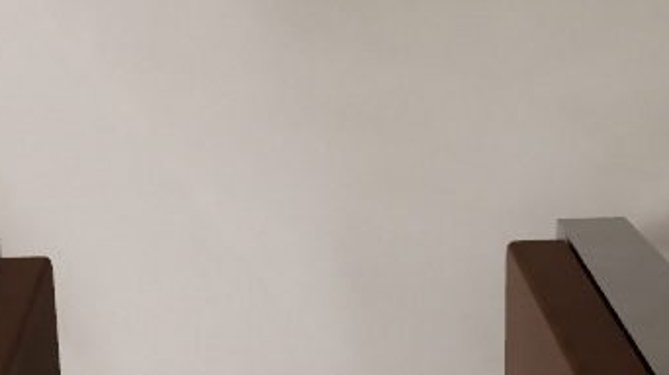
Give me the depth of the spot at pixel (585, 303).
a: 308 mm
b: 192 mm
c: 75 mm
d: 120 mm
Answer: c
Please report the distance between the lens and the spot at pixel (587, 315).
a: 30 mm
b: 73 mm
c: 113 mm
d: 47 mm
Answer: b
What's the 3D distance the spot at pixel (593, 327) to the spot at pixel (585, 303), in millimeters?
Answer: 3 mm
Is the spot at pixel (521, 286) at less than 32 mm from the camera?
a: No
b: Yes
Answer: a
